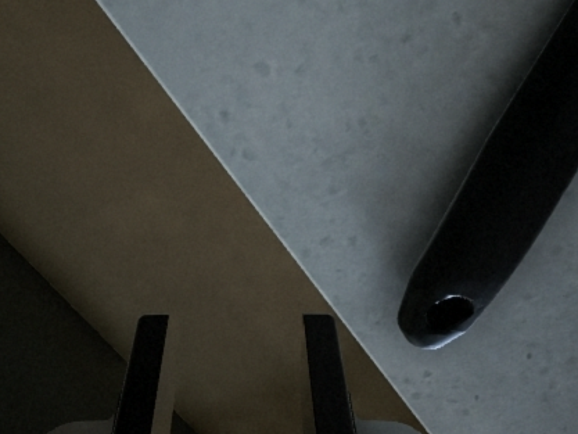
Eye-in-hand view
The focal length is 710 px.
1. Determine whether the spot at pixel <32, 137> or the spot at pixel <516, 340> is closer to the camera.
The spot at pixel <516, 340>
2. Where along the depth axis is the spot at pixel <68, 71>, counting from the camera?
40.4 cm
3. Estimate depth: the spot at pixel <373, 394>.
54.0 cm
